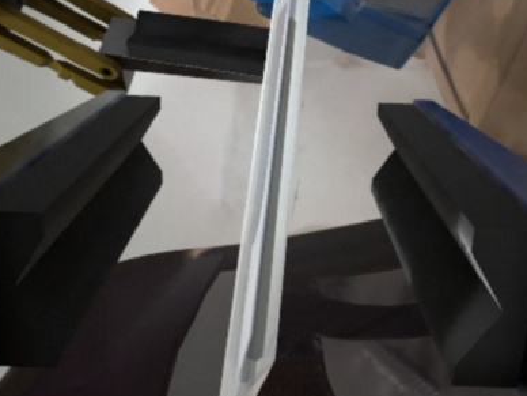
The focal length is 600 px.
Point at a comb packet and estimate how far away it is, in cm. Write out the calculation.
Position in the image: (264, 196)
Edges: (252, 158), (293, 163)
Size in pixels = sqrt((293 - 252)**2 + (163 - 158)**2) = 41 px
True size ~ 1.0 cm
Depth = focal length * true size / size in pixels = 600 * 1.0 / 41 = 14.6 cm
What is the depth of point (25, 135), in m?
0.093
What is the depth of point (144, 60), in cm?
25.3
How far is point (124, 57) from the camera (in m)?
0.253
